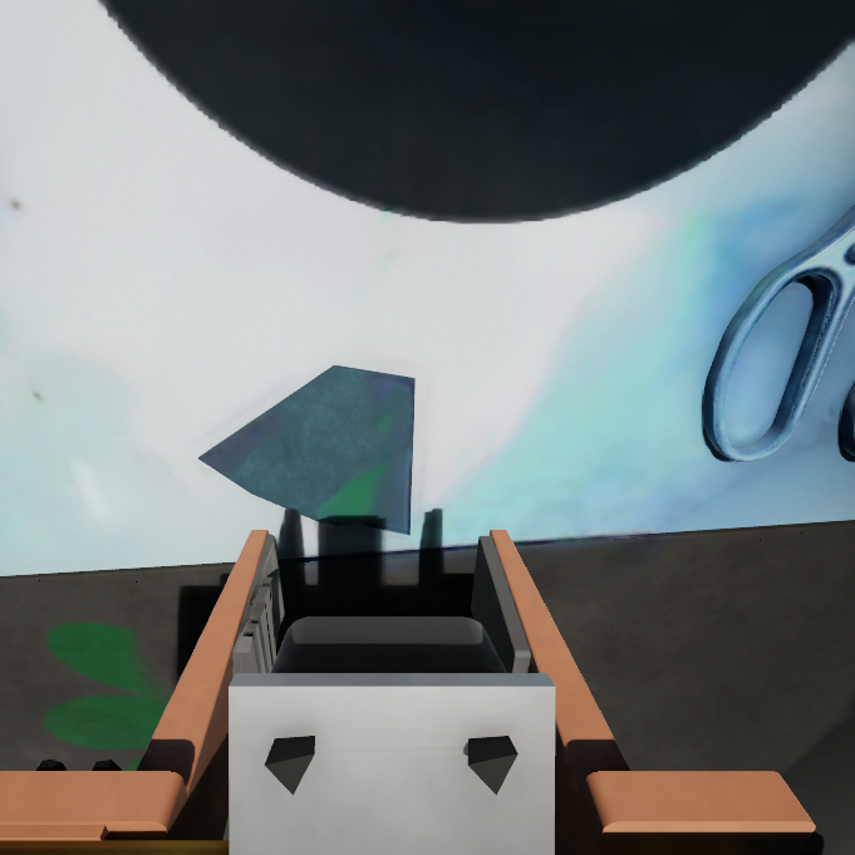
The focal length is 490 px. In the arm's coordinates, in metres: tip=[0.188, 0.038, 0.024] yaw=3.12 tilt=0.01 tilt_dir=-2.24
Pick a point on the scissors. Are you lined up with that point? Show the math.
Scissors: at (831, 281)
Where the gripper would land: (375, 440)
Error right in the picture ≈ 0.157 m
Error up in the picture ≈ 0.063 m
Picture right, in the arm's axes = (cos(yaw), sin(yaw)) = (cos(3.12), sin(3.12)) = (-1.000, 0.022)
Picture up, in the arm's axes = (-sin(yaw), cos(yaw)) = (-0.022, -1.000)
Move = error right × picture right + error up × picture up = 0.157 × (-1.000, 0.022) + 0.063 × (-0.022, -1.000) = (-0.158, -0.060) m
New position = tip + move = (0.188, 0.038) + (-0.158, -0.060) = (0.030, -0.022) m
Distance to move = √((-0.158)² + (-0.060)²) = 0.169 m
Lined up (within 0.02 m)? 0.169 ≥ 0.02, so no
